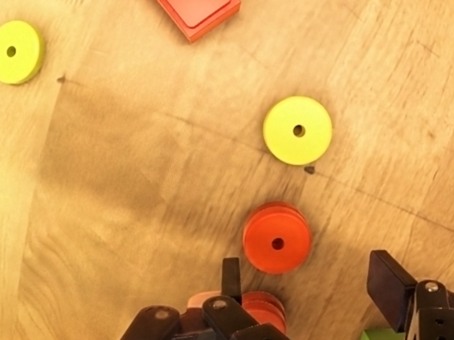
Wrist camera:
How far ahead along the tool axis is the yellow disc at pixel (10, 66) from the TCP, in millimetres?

45mm or so.

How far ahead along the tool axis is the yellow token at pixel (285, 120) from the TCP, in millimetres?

44mm or so.

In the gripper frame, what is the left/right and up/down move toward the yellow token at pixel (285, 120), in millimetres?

Move the gripper 3mm to the left and 63mm up.

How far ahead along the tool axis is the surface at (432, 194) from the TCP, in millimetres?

55mm or so.

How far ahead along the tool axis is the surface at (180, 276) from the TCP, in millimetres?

56mm or so.

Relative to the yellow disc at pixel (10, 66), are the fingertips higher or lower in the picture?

In the picture, the fingertips appear lower than the yellow disc at pixel (10, 66).

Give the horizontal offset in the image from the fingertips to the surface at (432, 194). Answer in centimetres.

9.6cm to the right.

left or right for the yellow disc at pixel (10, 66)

For the yellow disc at pixel (10, 66), it's left.

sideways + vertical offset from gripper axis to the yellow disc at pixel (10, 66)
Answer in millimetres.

The in-plane displacement from the gripper axis to the yellow disc at pixel (10, 66) amounts to 157mm to the left and 100mm up.

